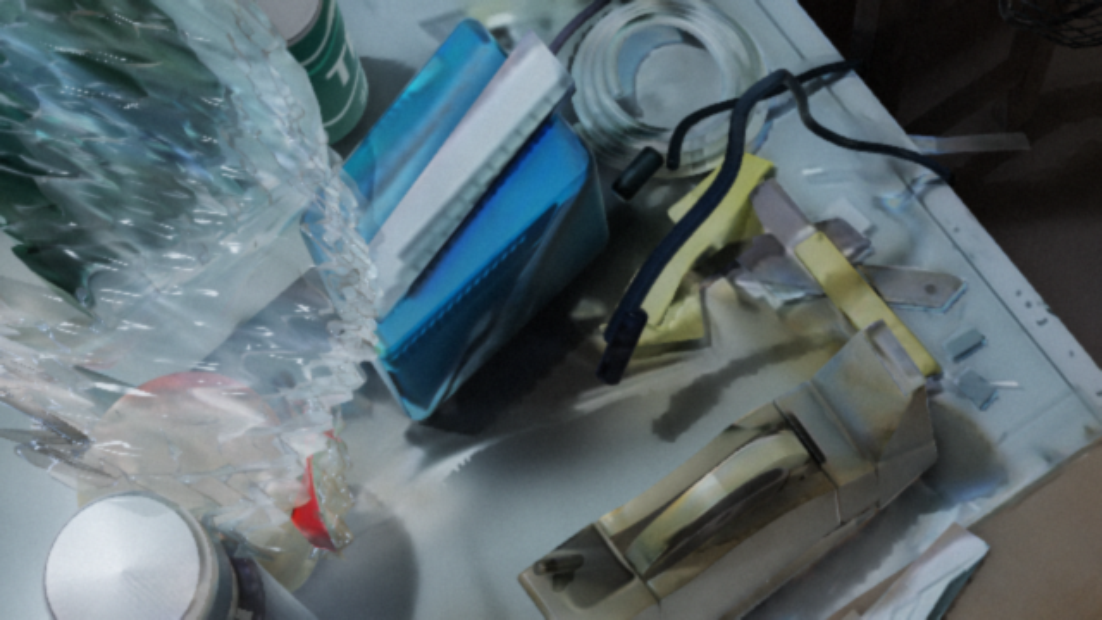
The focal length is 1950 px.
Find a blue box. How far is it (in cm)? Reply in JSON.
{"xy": [527, 207], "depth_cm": 91.8}
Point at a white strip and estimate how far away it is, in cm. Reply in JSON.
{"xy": [455, 197], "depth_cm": 91.7}
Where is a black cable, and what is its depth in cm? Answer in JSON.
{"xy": [619, 357], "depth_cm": 90.7}
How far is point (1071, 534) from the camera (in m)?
0.931
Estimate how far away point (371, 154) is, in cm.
93.2
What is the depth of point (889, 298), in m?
0.978
